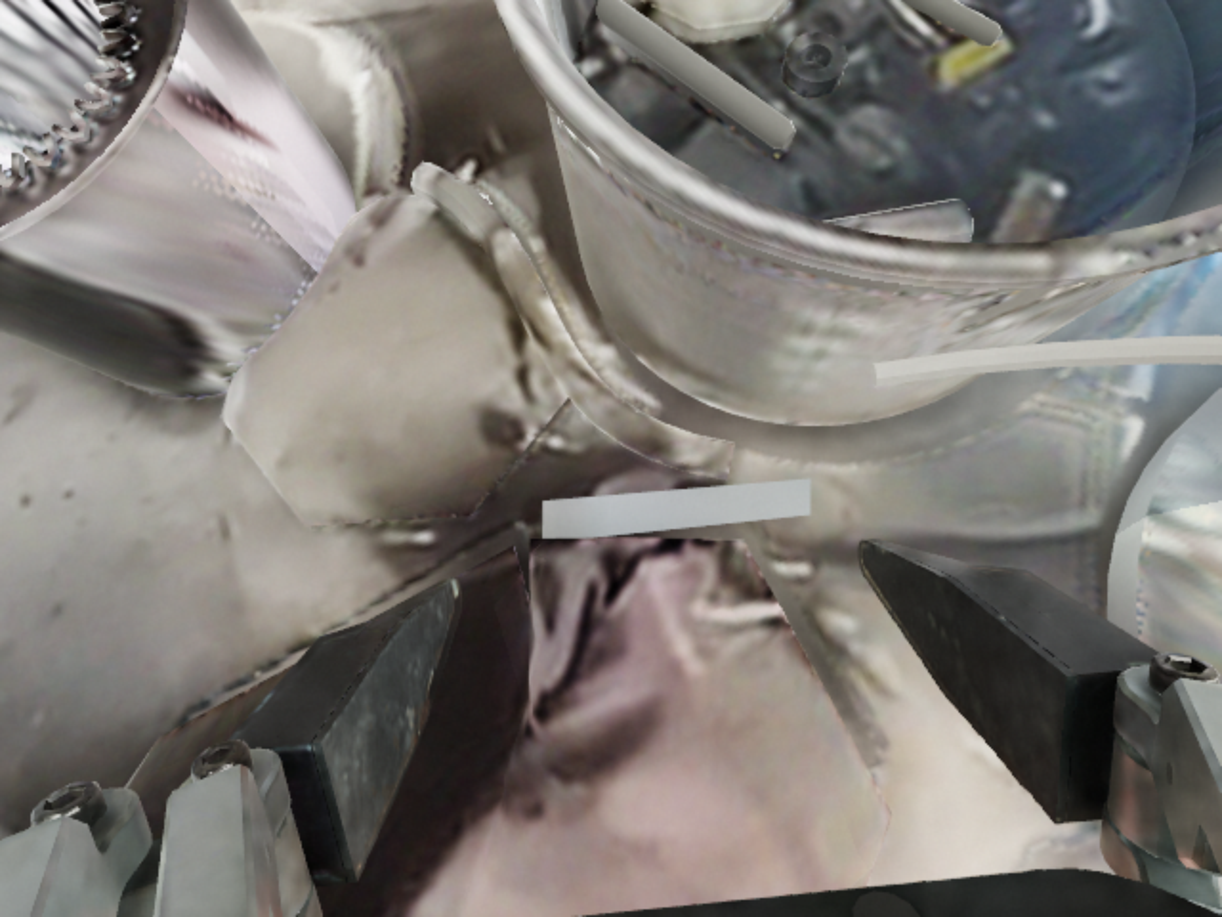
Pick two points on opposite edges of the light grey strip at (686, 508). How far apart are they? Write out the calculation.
Actual size ≈ 7.9 cm
Endpoints: (542, 521), (809, 498)
Size in the image = √((809 − 542)² + (521 − 498)²) = 268 px
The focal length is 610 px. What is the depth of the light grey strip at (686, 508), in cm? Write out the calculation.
Distance from the camera = focal length × actual size ÷ size in the image = 610 × 7.9 ÷ 268 = 18.0 cm
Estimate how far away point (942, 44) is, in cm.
15.8
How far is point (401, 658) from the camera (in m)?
0.10
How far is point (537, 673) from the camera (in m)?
0.15
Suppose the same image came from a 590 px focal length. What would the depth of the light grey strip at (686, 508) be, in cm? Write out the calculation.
Distance from the camera = focal length × actual size ÷ size in the image = 590 × 7.9 ÷ 268 = 17.4 cm
